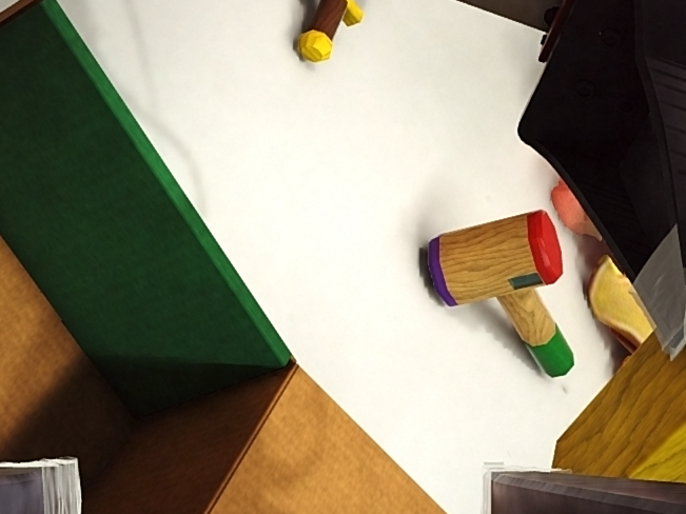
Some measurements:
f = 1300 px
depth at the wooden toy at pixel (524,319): 79.9 centimeters
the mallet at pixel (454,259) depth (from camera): 75.3 centimeters
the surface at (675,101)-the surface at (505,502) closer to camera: the surface at (505,502)
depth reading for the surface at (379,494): 47.6 centimeters
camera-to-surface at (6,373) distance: 47.2 centimeters
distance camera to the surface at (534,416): 83.0 centimeters
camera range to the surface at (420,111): 84.2 centimeters
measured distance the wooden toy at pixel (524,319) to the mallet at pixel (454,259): 7.5 centimeters
